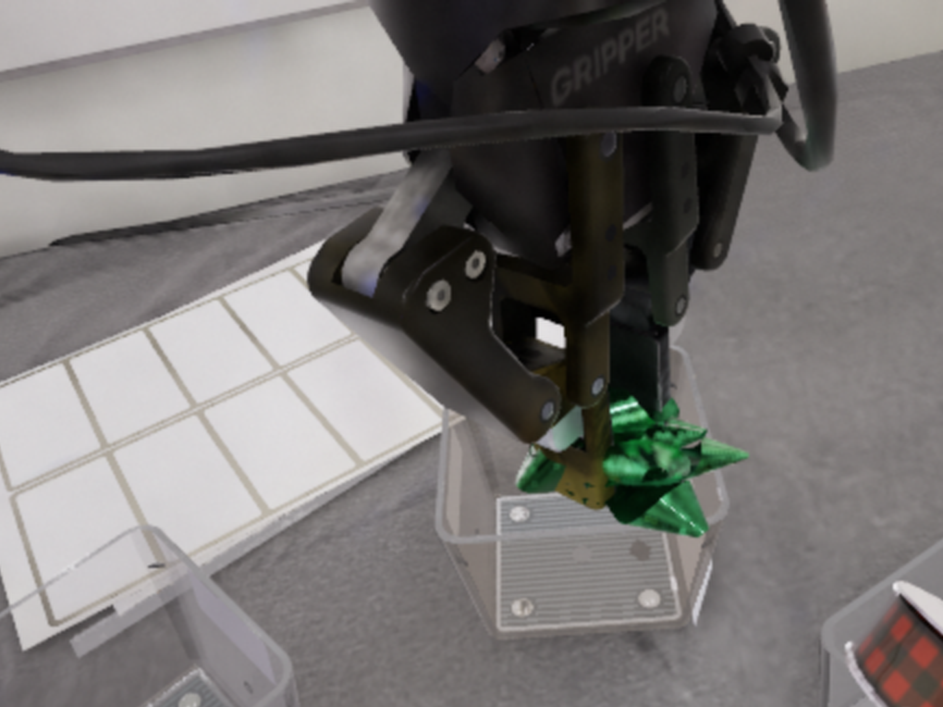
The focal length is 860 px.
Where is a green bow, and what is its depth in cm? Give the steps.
Pixel: (650, 488)
Endpoints: (654, 530), (679, 417)
Span in the image = √((679 − 654)² + (530 − 417)²) = 116 px
Real span ≈ 3.1 cm
Distance = focal length × real span ÷ span in the image = 860 × 3.1 ÷ 116 = 23.0 cm
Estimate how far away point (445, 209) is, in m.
0.155
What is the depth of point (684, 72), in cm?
17.5
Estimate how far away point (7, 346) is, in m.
0.557
